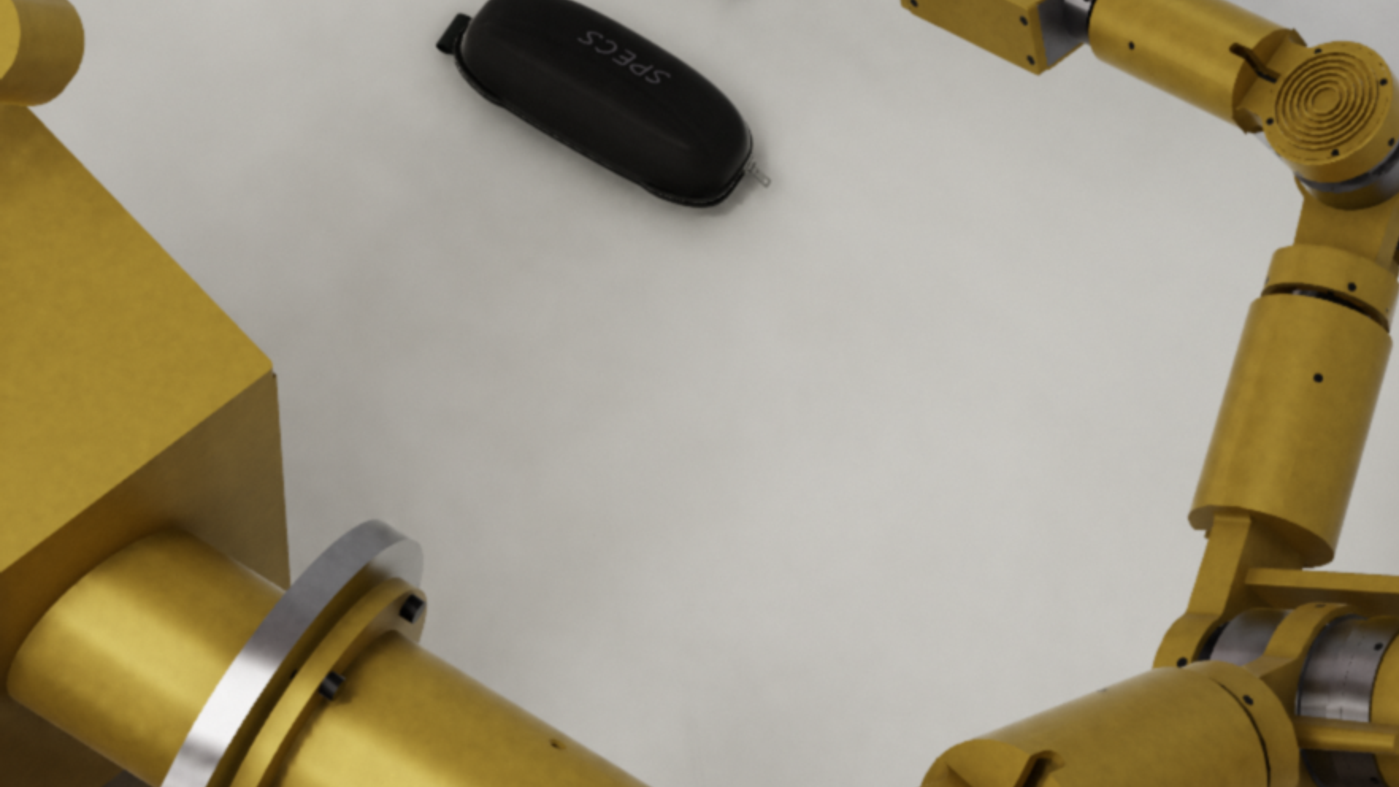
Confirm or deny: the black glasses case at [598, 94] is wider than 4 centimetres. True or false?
true
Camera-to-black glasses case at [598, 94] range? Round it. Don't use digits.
two hundred twenty-eight centimetres
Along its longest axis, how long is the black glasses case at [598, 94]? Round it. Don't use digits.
eighteen centimetres
